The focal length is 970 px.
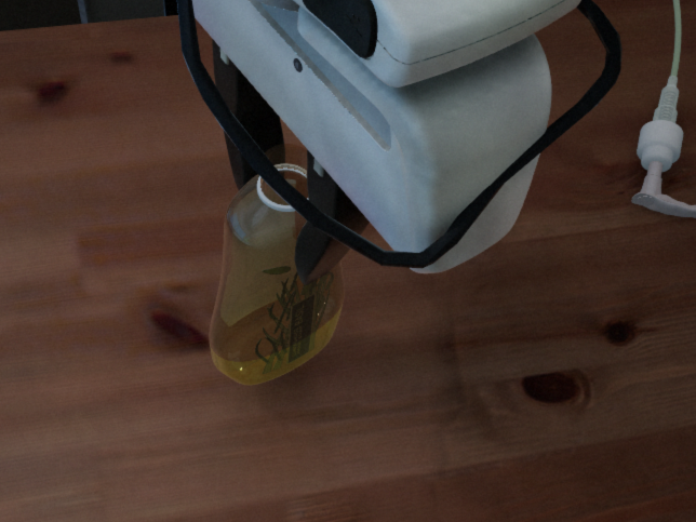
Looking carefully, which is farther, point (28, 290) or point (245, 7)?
point (28, 290)

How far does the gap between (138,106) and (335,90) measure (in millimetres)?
371

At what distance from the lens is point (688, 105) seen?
693 mm

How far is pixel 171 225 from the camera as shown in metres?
0.593

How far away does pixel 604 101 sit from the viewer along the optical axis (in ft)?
2.259

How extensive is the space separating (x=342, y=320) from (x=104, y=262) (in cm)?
14.6

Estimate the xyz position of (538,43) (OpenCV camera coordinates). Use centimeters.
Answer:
(5.4, -6.1, 27.8)

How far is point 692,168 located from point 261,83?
1.339ft

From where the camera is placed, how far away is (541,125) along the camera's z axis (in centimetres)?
28.5

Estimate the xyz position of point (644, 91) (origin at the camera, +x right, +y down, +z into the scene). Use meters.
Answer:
(0.210, -0.119, 0.698)

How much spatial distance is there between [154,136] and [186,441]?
0.219m

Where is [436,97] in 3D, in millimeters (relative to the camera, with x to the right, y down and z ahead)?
(23, -43, 262)

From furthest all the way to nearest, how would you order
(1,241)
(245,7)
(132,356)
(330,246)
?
(1,241), (132,356), (330,246), (245,7)

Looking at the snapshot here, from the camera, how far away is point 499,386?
54.8 centimetres

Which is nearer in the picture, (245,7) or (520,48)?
(520,48)

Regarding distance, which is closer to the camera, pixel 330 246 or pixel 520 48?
pixel 520 48

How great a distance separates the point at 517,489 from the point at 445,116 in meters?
0.303

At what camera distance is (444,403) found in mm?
538

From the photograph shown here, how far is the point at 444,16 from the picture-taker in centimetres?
23.7

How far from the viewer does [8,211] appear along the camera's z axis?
588 millimetres

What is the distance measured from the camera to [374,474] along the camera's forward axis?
50.9 cm

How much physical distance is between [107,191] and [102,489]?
0.649 feet

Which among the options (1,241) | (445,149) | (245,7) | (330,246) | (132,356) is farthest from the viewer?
(1,241)
